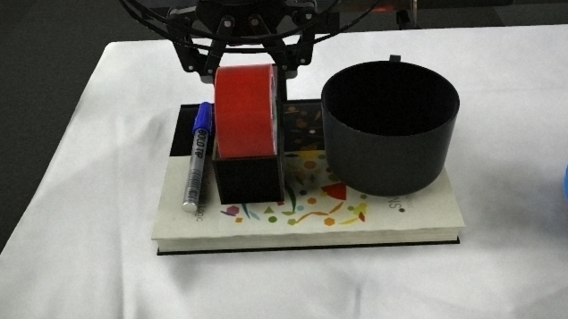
Operator: Can you tell how far the black cup @ (386, 105) is from the camera (m)?
Robot: I'd say 0.599 m.
Operator: From the camera's viewpoint, is the red tape roll @ (257, 106) closer in than the surface at (101, 48)? Write 1 for yes and 0 for no.
Robot: 1
Operator: Would the surface at (151, 90) be farther from the viewpoint than the pen @ (191, 188)? Write 1 for yes and 0 for no.
Robot: 1
Operator: Check whether the distance from the camera to the surface at (379, 204) is below 1 m. Write 1 for yes and 0 for no.
Robot: 1
Operator: How far would I have to move to get from the surface at (265, 261) to the surface at (428, 49) in a straight line (m)?
Robot: That's roughly 0.433 m.
Operator: Quick one: depth of the surface at (369, 314) (m)?
Robot: 0.475 m from the camera.
Operator: Please estimate how far the pen @ (191, 188) lies from the black cup @ (386, 105). I need it in m.
Robot: That's roughly 0.221 m.
